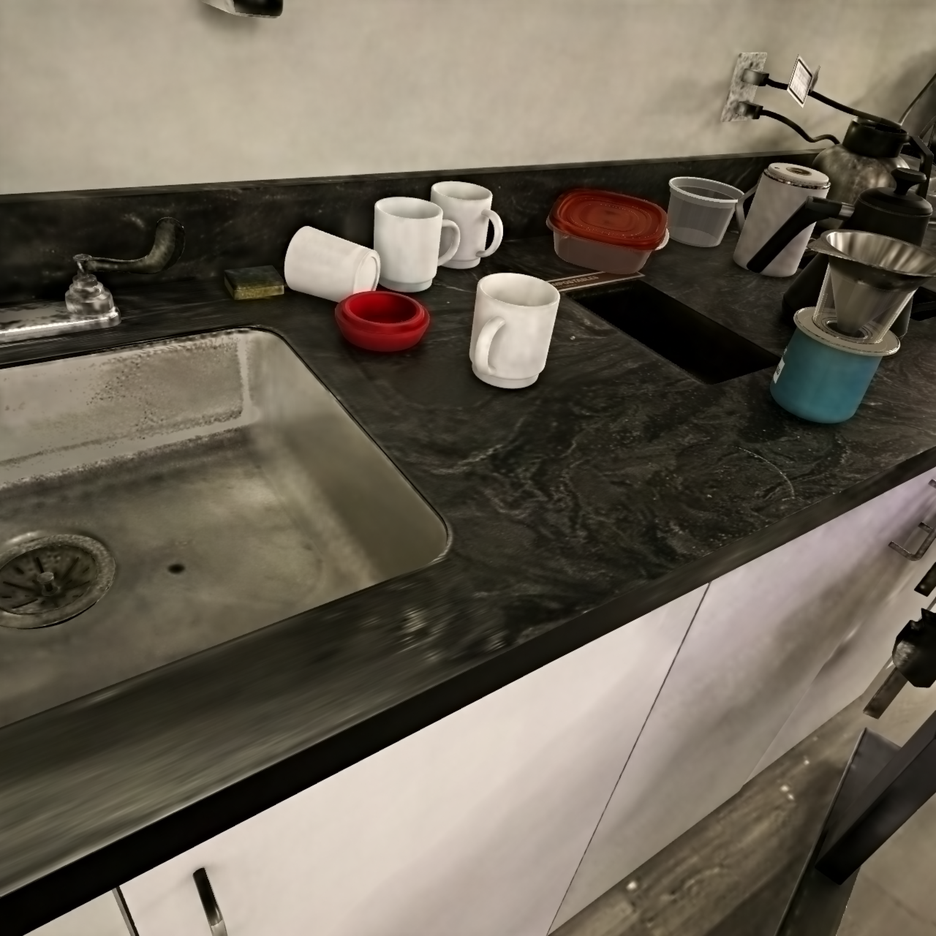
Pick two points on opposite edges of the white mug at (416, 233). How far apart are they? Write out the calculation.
Real size ≈ 11.1 cm
Edges: (416, 198), (416, 291)
Size in pixels = 291 − 198 = 93 px
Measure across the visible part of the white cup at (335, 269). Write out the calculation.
Real size ≈ 10.5 cm
Edges: (286, 253), (377, 283)
Size in pixels = √((377 − 286)² + (283 − 253)²) = 96 px
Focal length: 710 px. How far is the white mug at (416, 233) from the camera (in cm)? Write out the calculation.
Distance from the camera = focal length × real size ÷ size in pixels = 710 × 11.1 ÷ 93 = 84.7 cm
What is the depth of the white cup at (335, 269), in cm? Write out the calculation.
Distance from the camera = focal length × real size ÷ size in pixels = 710 × 10.5 ÷ 96 = 77.7 cm
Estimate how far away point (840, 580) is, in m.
0.861
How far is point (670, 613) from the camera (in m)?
0.603
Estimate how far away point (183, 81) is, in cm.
72.1
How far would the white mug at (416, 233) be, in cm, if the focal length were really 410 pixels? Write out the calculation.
Distance from the camera = focal length × real size ÷ size in pixels = 410 × 11.1 ÷ 93 = 48.9 cm
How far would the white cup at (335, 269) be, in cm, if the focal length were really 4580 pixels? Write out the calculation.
Distance from the camera = focal length × real size ÷ size in pixels = 4580 × 10.5 ÷ 96 = 500.9 cm
